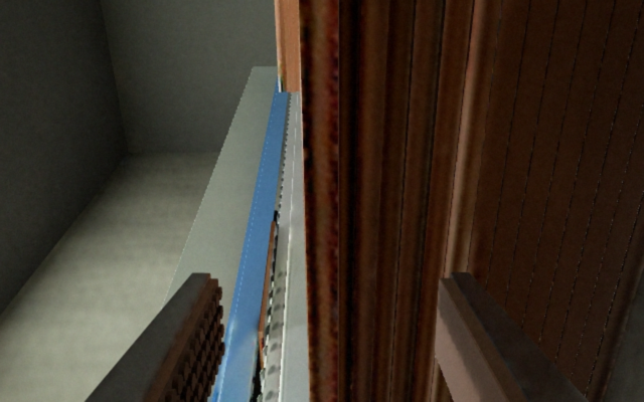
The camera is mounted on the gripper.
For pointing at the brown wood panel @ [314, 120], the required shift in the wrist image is up.
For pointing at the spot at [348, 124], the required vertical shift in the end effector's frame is up.
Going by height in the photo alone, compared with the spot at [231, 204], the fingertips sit lower.
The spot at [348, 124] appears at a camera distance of 0.18 m.
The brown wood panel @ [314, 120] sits 0.12 m from the camera.
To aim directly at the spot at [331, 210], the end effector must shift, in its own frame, up.
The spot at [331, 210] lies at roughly 0.13 m from the camera.
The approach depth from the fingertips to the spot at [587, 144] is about 0.07 m.
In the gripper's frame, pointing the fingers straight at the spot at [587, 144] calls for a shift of 0.09 m to the right and 0.03 m up.
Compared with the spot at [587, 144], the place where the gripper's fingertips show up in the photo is lower.
